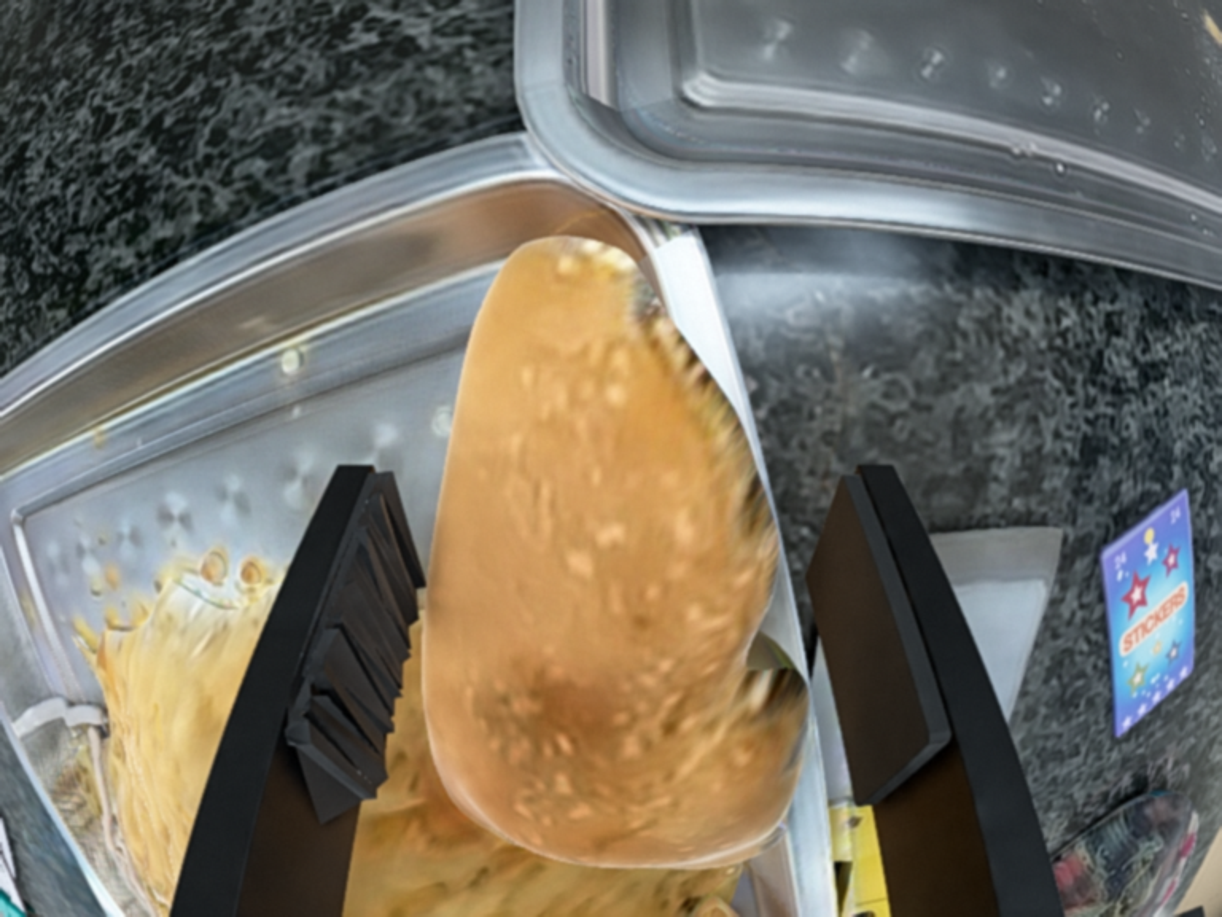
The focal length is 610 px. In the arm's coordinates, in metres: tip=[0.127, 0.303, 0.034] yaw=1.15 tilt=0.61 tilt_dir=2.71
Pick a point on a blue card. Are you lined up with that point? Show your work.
Blue card: at (1146, 602)
Spot straight below the gripper: (613, 489)
Error right in the picture ≈ 0.187 m
Error up in the picture ≈ -0.044 m
Picture right, in the arm's axes = (cos(yaw), sin(yaw)) = (cos(1.15), sin(1.15)) = (0.408, 0.913)
Picture up, in the arm's axes = (-sin(yaw), cos(yaw)) = (-0.913, 0.408)
Move = error right × picture right + error up × picture up = 0.187 × (0.408, 0.913) + (-0.044) × (-0.913, 0.408) = (0.116, 0.153) m
Target = tip + move = (0.127, 0.303) + (0.116, 0.153) = (0.243, 0.456) m
Distance to move = √(0.116² + 0.153²) = 0.192 m
Lined up (within 0.02 m)? 0.192 ≥ 0.02, so no
